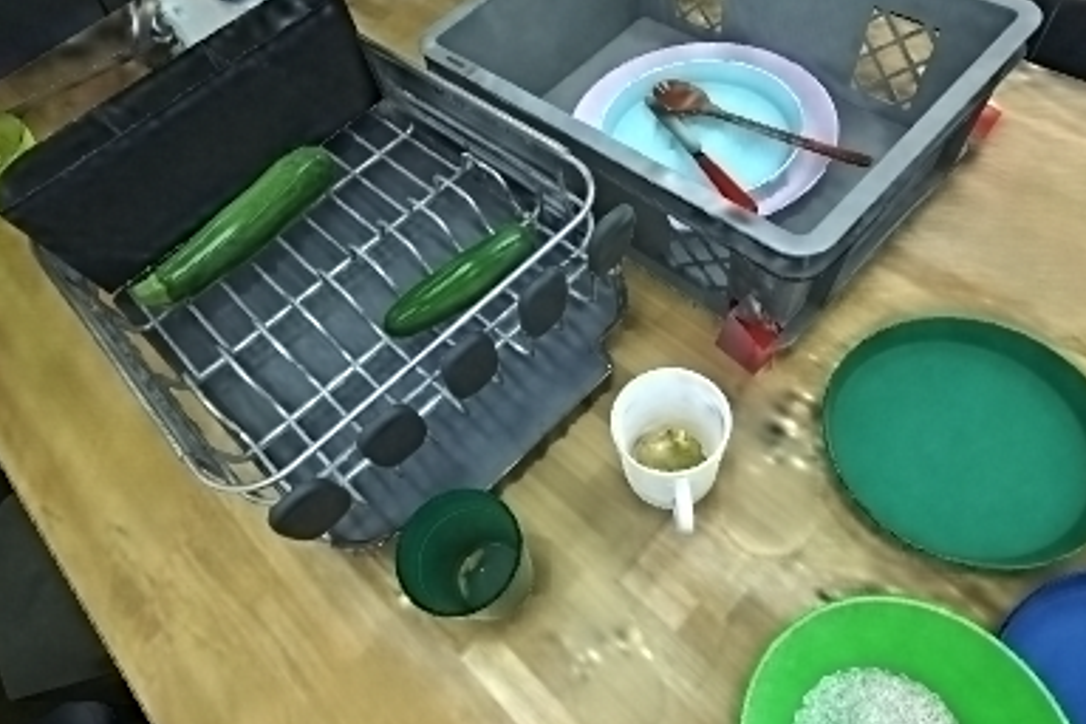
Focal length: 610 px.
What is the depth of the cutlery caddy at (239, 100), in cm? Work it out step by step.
True size ≈ 29.9 cm
Opposite edges: (40, 242), (353, 19)
Size in pixels = √((353 − 40)² + (242 − 19)²) = 384 px
Distance from the camera = focal length × true size / size in pixels = 610 × 29.9 / 384 = 47.5 cm
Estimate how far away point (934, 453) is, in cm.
42.1
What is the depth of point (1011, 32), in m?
0.428
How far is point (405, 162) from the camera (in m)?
0.578
